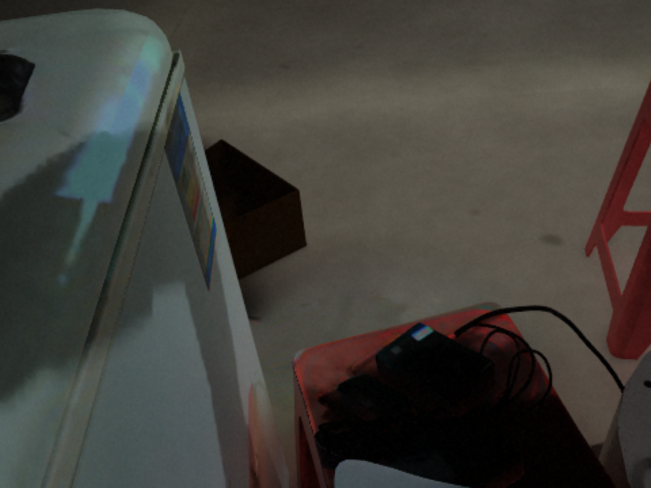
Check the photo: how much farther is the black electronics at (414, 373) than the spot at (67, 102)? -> About 248 millimetres.
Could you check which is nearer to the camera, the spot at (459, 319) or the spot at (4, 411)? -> The spot at (4, 411).
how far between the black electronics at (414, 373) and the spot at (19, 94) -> About 438 millimetres.
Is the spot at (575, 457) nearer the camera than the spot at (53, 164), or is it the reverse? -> The spot at (53, 164).
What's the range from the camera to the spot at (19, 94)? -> About 380 millimetres.
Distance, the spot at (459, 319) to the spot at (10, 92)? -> About 538 millimetres.
